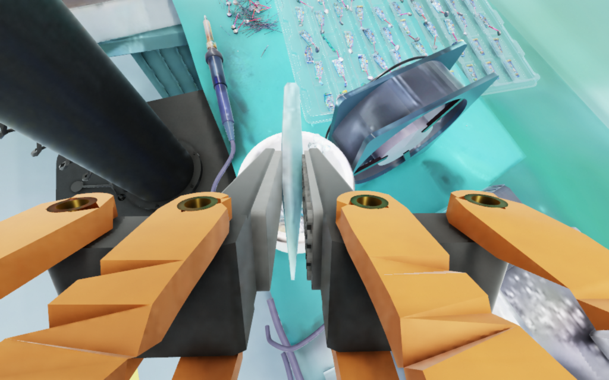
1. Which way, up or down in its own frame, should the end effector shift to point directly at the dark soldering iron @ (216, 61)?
Move up.
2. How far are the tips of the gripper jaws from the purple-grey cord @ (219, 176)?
About 18.3 cm.
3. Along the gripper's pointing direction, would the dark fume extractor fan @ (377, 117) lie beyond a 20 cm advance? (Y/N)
N
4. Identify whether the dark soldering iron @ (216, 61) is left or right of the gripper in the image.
Looks like left.
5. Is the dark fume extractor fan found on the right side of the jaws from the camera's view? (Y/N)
Y
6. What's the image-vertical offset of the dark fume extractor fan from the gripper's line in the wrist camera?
Just 1.8 cm up.
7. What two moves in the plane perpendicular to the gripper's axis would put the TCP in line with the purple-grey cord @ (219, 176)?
Go 8.1 cm left and 4.8 cm down.
